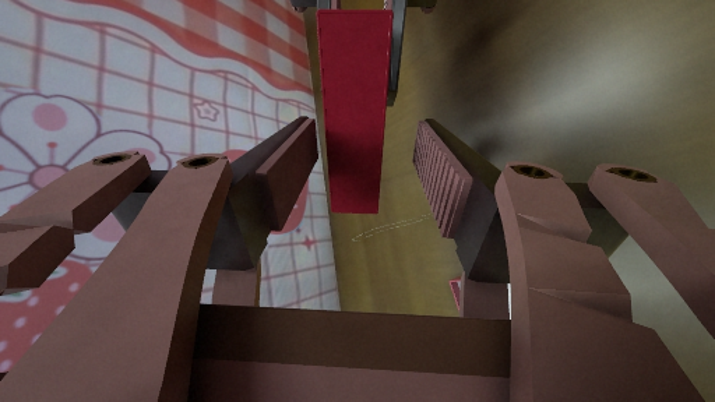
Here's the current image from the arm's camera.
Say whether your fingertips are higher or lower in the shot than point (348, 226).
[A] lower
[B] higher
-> B
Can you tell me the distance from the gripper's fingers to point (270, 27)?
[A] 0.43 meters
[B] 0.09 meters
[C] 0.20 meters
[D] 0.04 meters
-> A
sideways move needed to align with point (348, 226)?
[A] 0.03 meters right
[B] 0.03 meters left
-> B
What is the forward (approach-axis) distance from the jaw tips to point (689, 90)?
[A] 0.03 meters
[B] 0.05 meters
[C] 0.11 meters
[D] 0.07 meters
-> B
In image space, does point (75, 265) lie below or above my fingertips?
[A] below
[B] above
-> A
